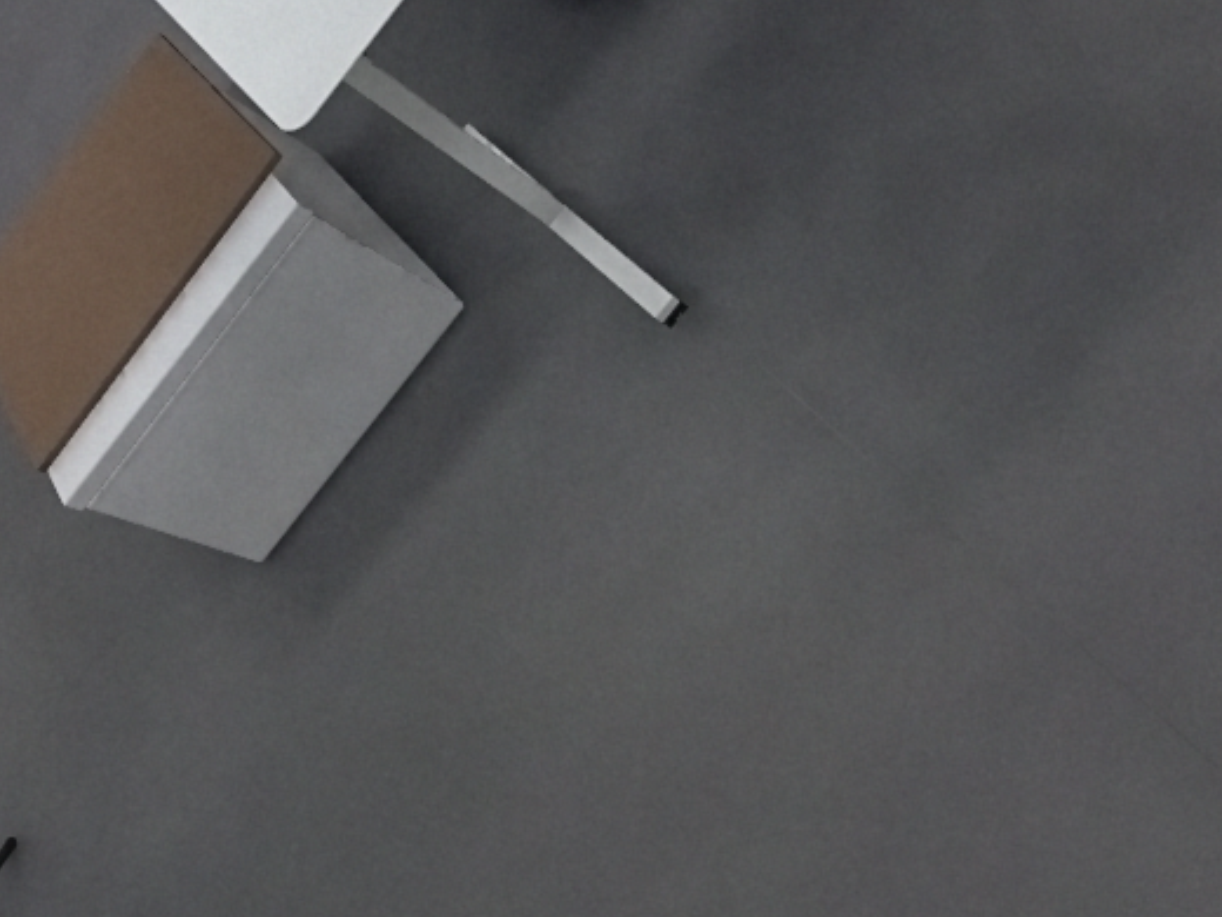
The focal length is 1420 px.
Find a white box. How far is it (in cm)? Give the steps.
Position in the image: (339, 278)
Opposite edges: (188, 538), (347, 184)
Size in the image = sqrt((347 - 188)^2 + (538 - 184)^2) = 388 px
Physical size ≈ 66.6 cm
Depth = focal length * physical size / size in the image = 1420 * 66.6 / 388 = 243.7 cm
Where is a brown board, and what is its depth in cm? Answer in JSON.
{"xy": [83, 229], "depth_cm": 239.8}
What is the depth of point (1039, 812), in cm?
161.3
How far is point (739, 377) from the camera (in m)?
2.065
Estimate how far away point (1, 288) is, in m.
2.483
